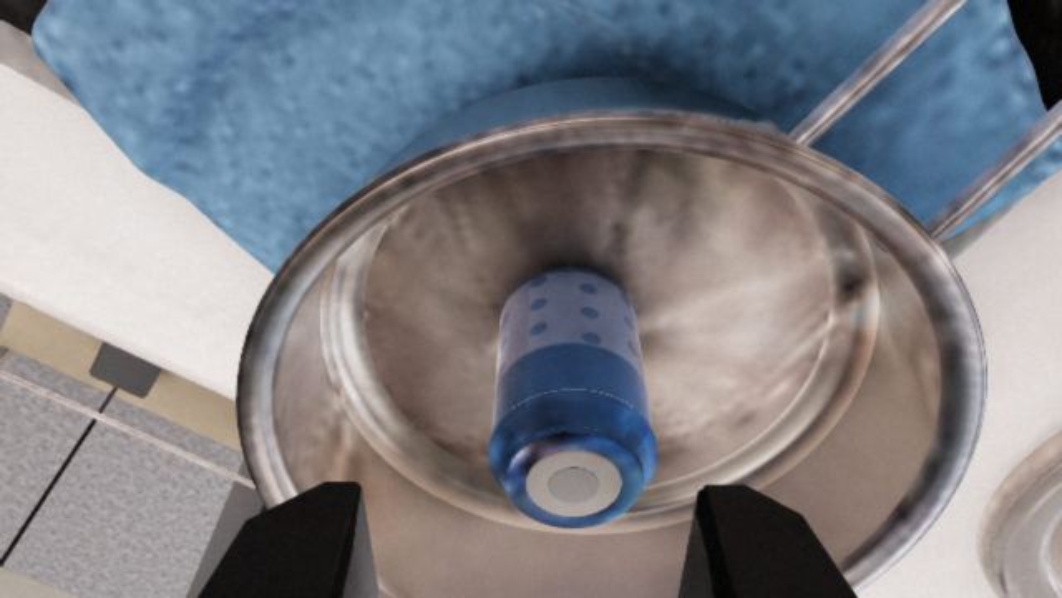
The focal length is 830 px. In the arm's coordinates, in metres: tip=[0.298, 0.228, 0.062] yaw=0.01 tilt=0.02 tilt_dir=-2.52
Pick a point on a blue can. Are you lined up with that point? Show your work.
Blue can: pixel (548, 394)
Spot straight below the gripper: (528, 489)
Offset right in the picture ≈ 0.002 m
Offset up in the picture ≈ 0.011 m
Picture right, in the arm's axes = (cos(yaw), sin(yaw)) = (cos(0.01), sin(0.01)) = (1.000, 0.010)
Picture up, in the arm's axes = (-sin(yaw), cos(yaw)) = (-0.010, 1.000)
Move = offset right * picture right + offset up * picture up = 0.002 * (1.000, 0.010) + 0.011 * (-0.010, 1.000) = (0.002, 0.011) m
Target = tip + move = (0.298, 0.228) + (0.002, 0.011) = (0.300, 0.239) m
Distance to move = sqrt(0.002^2 + 0.011^2) = 0.011 m
Lined up (within 0.02 m)? 0.011 < 0.02, so yes
